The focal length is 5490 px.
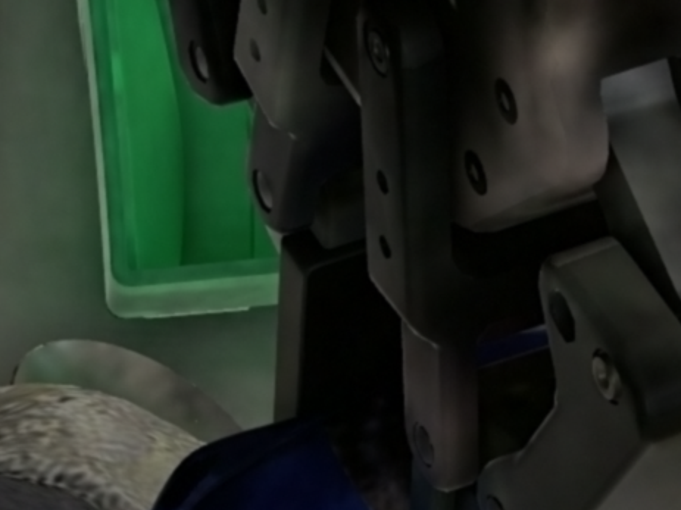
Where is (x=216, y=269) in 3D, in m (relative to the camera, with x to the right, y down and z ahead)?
(-0.020, 0.002, 0.871)

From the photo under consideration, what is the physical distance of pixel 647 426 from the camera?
57.1cm

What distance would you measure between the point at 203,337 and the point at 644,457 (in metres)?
0.33

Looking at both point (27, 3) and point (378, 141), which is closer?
point (378, 141)

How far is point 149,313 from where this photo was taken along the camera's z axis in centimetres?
88.2

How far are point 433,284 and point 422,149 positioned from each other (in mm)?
19

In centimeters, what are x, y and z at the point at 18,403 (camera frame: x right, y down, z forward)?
(-4.9, 2.3, 83.4)

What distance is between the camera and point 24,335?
0.90 meters

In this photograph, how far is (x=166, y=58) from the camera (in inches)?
36.23

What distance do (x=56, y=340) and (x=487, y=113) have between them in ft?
1.04

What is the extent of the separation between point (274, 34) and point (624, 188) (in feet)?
0.20

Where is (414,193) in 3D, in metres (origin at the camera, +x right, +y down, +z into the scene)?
(0.008, -0.007, 0.603)

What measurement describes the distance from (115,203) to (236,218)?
0.04 m

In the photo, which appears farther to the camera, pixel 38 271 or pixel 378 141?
pixel 38 271

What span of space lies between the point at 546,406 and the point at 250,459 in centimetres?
5.7

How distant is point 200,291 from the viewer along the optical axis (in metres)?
0.88

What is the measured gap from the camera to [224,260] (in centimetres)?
90.8

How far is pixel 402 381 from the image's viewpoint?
2.217 feet

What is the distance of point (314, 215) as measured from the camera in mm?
658

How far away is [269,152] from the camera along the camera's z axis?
2.143 ft
